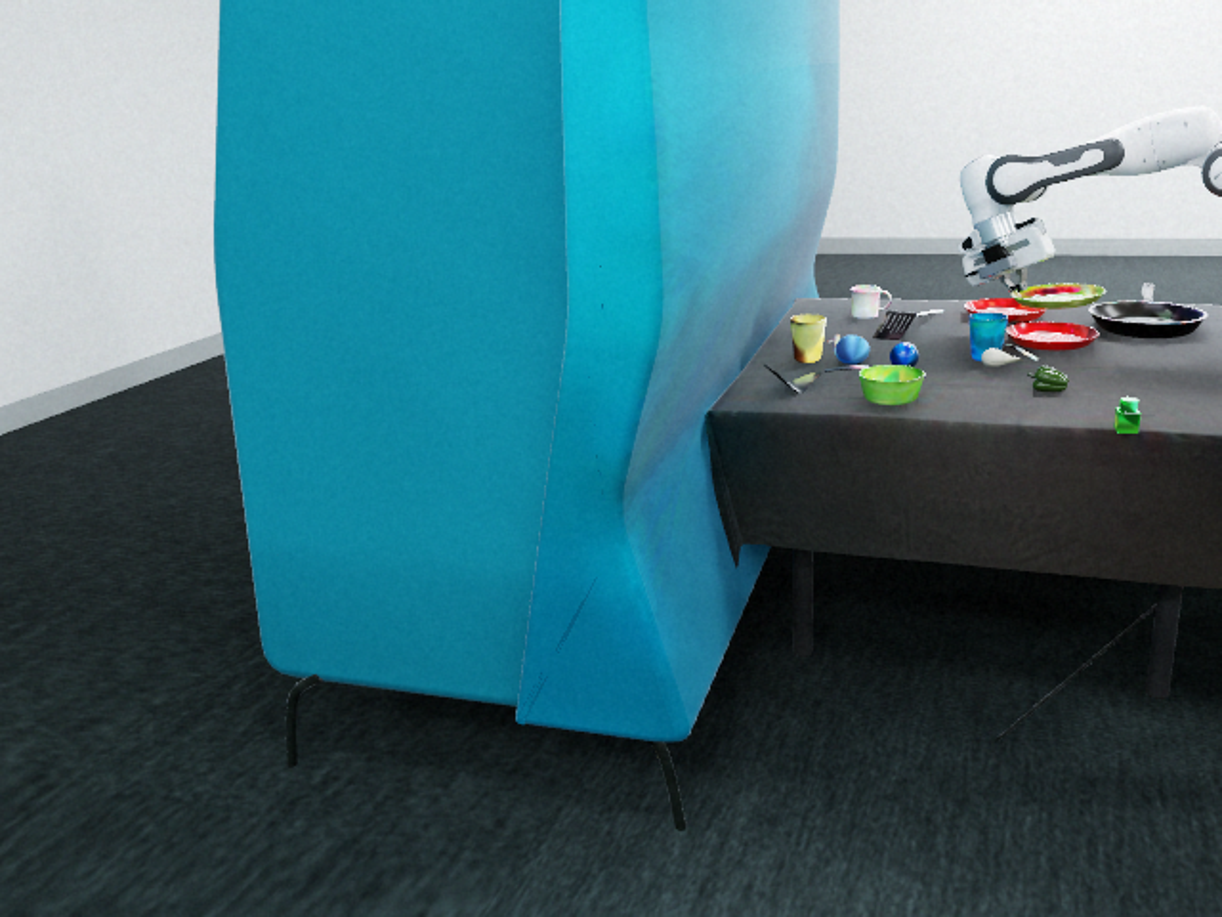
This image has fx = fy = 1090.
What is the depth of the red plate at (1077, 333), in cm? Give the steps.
Physical size ≈ 18.6 cm
Opposite edges: (1010, 337), (1097, 337)
Apparent size = 1097 − 1010 = 87 px
Distance from the camera = focal length × physical size ÷ apparent size = 1090 × 18.6 ÷ 87 = 233.0 cm
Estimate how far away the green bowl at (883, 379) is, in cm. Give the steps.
Physical size ≈ 10.6 cm
Opposite edges: (861, 384), (922, 384)
Apparent size = 922 − 861 = 61 px
Distance from the camera = focal length × physical size ÷ apparent size = 1090 × 10.6 ÷ 61 = 189.4 cm
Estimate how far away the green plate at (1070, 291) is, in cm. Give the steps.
Physical size ≈ 19.0 cm
Opposite edges: (1014, 299), (1105, 293)
Apparent size = √((1105 − 1014)² + (299 − 293)²) = 91 px
Distance from the camera = focal length × physical size ÷ apparent size = 1090 × 19.0 ÷ 91 = 227.6 cm
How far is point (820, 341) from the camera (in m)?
2.275
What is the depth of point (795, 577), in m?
2.200
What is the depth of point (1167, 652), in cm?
200.3
